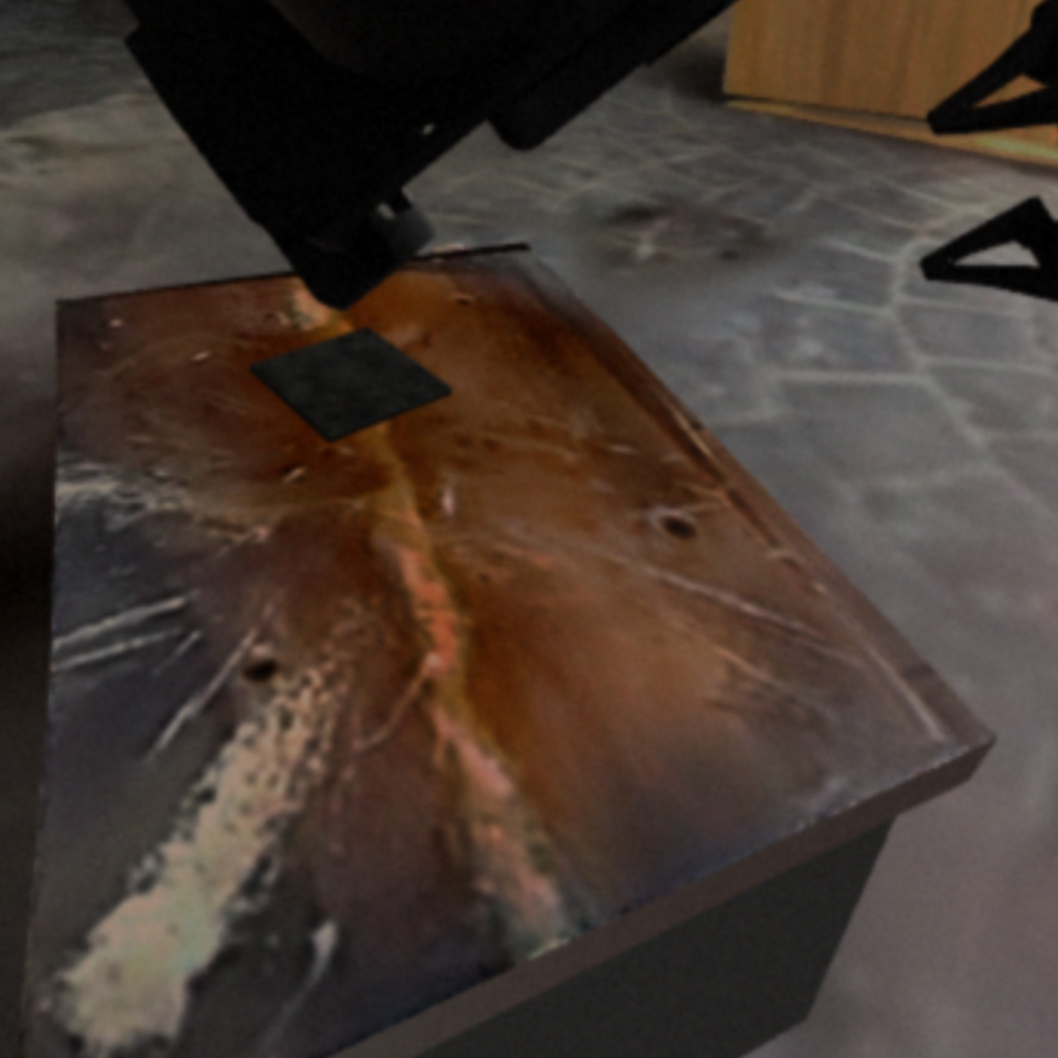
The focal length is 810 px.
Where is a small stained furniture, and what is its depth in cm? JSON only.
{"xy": [425, 925], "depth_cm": 16.6}
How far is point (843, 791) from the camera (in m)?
0.196
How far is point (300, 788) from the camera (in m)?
0.187
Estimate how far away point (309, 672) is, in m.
0.212
